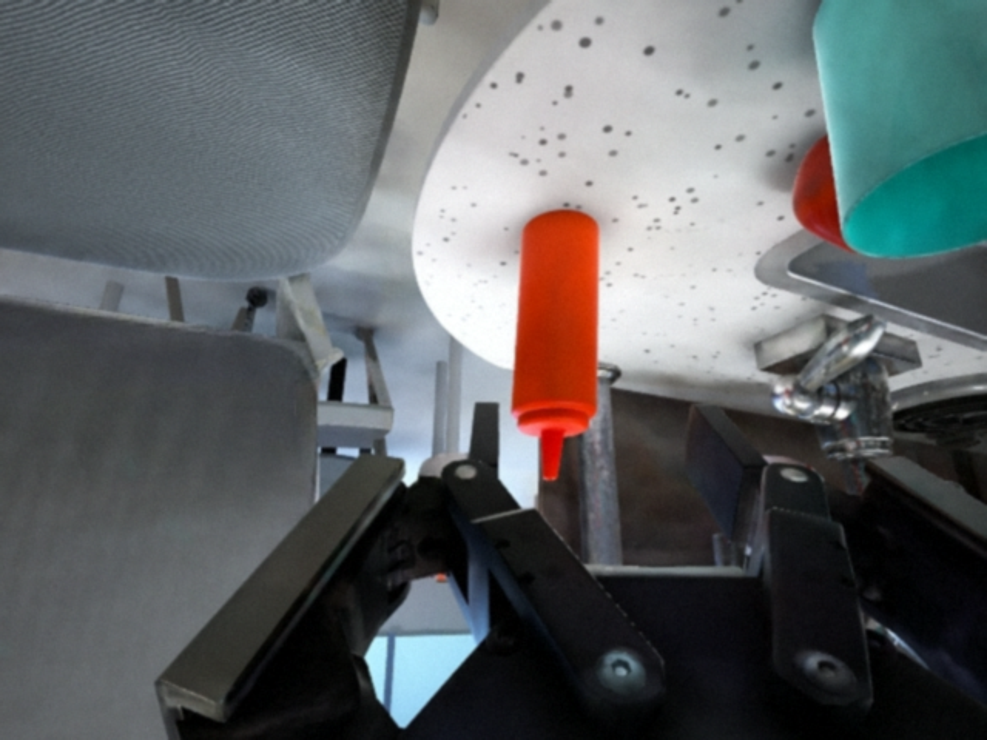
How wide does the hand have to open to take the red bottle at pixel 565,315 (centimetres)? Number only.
3.3
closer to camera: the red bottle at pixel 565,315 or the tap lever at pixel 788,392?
red bottle
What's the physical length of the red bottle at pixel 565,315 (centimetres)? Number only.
11.1
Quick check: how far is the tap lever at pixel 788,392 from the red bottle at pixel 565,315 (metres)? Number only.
0.178
